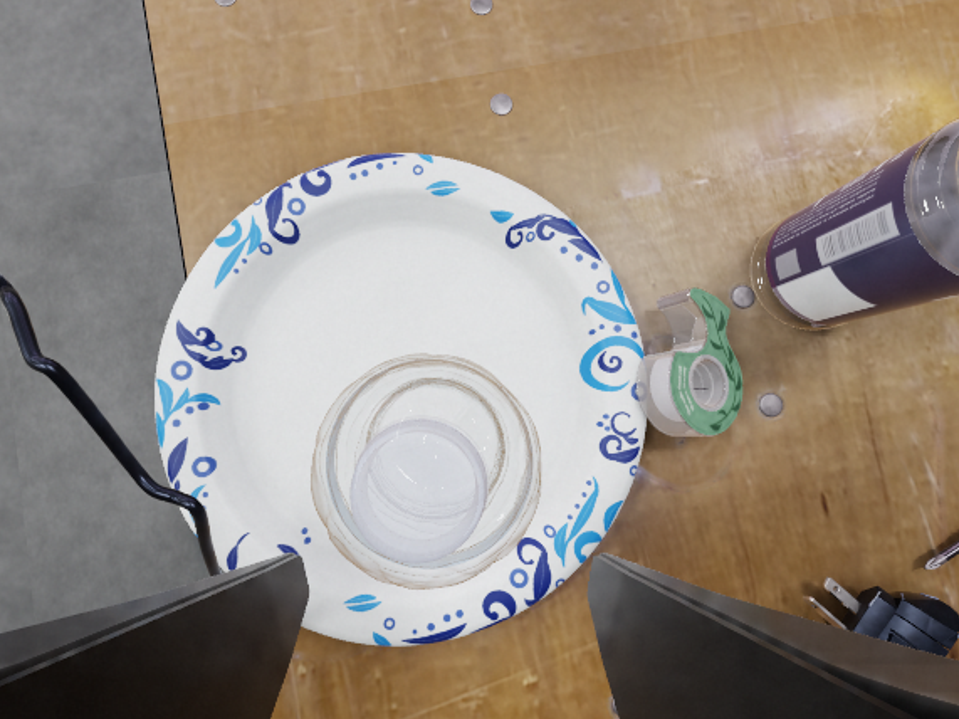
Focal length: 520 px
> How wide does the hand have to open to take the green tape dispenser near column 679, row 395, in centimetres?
5.1 centimetres
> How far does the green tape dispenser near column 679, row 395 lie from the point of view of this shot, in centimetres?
24.9 centimetres
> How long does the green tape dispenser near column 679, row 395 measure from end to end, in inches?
3.0 inches
